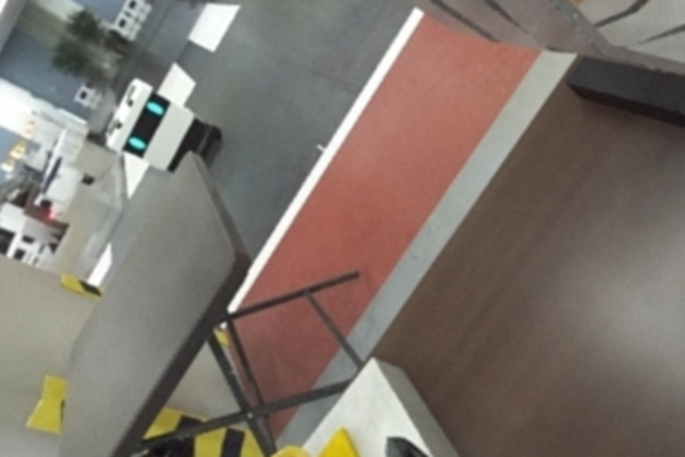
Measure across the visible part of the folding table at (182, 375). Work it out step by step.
True size: about 67.0 cm
Endpoints: (87, 319), (270, 428)
Apparent size = sqrt((270 - 87)^2 + (428 - 319)^2) = 213 px
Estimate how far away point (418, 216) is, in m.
1.777
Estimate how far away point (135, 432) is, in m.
1.058
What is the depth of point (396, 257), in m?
1.779
